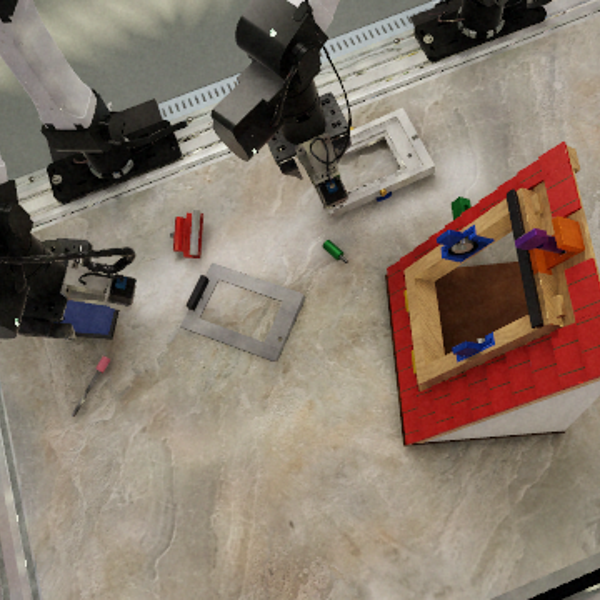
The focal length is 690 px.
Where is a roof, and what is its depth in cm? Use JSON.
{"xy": [550, 377], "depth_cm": 64.6}
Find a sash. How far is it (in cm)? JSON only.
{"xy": [405, 149], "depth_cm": 98.3}
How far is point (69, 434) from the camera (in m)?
0.894
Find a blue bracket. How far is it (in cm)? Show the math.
Pixel: (459, 242)
Endpoints: (440, 244), (486, 244)
Span in the image = 486 - 440 = 46 px
Actual span ≈ 5.1 cm
Distance = focal length × actual span / span in the image = 690 × 5.1 / 46 = 76.5 cm
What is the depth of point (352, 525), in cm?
81.4
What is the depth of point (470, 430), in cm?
79.2
